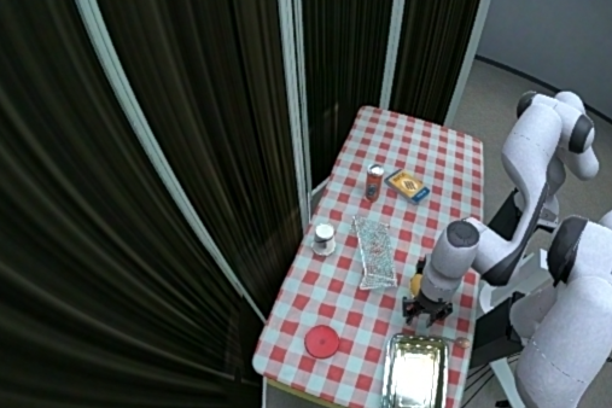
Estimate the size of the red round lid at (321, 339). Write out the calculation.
Physical span ≈ 9.9 cm
Edge pixels: (321, 324), (321, 359)
Span in pixels = 359 − 324 = 35 px
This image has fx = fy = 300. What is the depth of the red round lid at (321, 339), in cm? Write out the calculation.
Depth = focal length × physical span ÷ span in pixels = 300 × 9.9 ÷ 35 = 84.9 cm
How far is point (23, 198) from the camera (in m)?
0.190
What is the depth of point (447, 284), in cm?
59.2
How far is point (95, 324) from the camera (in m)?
0.310
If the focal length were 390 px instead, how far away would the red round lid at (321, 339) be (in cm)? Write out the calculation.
Depth = focal length × physical span ÷ span in pixels = 390 × 9.9 ÷ 35 = 110.3 cm
